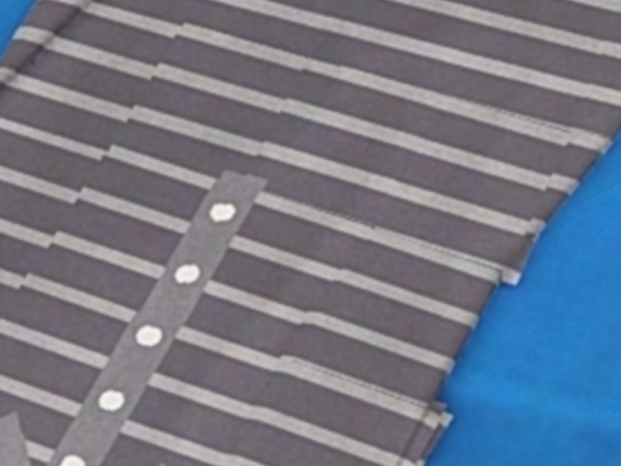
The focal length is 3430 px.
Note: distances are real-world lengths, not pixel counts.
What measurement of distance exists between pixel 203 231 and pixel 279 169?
0.05m

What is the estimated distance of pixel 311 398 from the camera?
1.43m

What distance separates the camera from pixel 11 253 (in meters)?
1.49

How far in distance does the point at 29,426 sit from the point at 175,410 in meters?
0.06

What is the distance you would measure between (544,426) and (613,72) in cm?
18.9

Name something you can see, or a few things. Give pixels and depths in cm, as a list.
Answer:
- shirt (227, 128): 152.7 cm

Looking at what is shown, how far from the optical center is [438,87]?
5.040 feet

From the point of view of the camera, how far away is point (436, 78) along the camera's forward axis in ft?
5.05

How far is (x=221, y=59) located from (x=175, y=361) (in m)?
0.17

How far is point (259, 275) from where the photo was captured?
4.850 ft

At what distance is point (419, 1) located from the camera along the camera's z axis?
156.7cm

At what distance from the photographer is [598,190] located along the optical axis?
1.50 metres

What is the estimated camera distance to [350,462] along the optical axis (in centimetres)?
141.4

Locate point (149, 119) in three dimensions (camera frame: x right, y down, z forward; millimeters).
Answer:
(-72, -51, 1532)

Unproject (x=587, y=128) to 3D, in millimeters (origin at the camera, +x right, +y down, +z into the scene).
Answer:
(122, -46, 1519)
